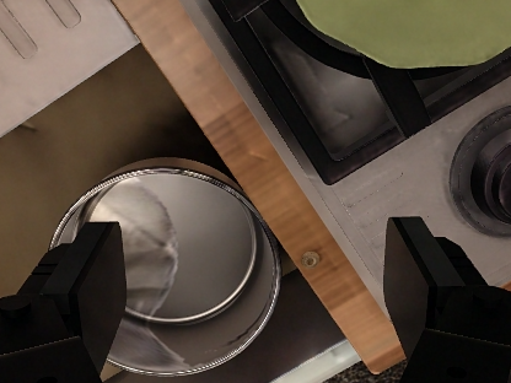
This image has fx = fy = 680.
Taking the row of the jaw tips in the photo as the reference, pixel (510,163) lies above it.
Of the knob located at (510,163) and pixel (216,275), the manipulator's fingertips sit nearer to the knob located at (510,163).
